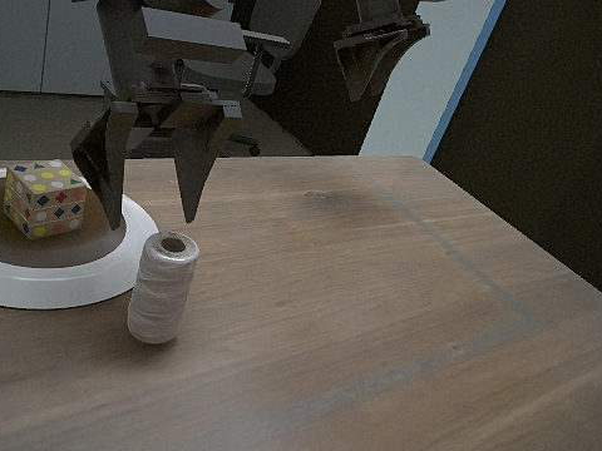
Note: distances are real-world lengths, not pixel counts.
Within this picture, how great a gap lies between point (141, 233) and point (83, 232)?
0.063 m

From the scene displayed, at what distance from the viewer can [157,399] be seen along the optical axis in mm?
508

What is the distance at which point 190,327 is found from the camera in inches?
23.35

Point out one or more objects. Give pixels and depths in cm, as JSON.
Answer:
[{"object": "white thread spool", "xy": [154, 323], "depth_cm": 54.0}, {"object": "wooden cube", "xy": [60, 194], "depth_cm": 59.8}]

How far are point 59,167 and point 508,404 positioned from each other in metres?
0.549

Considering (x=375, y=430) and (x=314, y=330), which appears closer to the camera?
(x=375, y=430)

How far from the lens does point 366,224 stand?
2.945 ft

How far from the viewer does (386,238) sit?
88.1 cm

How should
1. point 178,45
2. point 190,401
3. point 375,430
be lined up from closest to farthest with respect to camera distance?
point 178,45
point 190,401
point 375,430

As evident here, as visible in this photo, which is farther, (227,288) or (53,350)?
(227,288)

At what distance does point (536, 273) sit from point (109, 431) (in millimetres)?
711

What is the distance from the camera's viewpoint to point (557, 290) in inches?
35.94

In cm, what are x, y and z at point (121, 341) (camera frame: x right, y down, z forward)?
(-16.7, 10.8, 55.0)

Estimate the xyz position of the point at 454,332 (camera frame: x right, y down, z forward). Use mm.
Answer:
(191, 133, 729)

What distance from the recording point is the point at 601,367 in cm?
76.5

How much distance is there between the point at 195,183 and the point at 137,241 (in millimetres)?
132

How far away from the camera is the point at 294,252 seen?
769 mm

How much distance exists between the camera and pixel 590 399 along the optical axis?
0.699 metres
